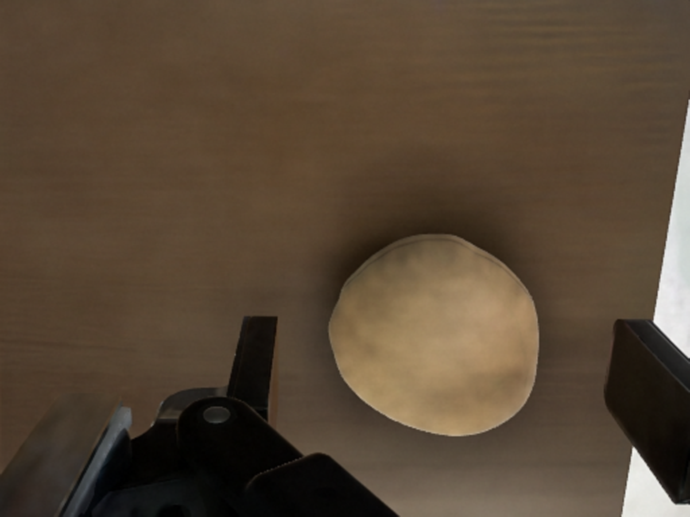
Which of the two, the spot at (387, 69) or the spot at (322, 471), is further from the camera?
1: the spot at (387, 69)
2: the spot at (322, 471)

1

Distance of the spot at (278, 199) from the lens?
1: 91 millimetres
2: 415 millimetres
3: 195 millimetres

3

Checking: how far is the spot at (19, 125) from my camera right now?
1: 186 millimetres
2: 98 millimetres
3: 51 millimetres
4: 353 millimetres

1

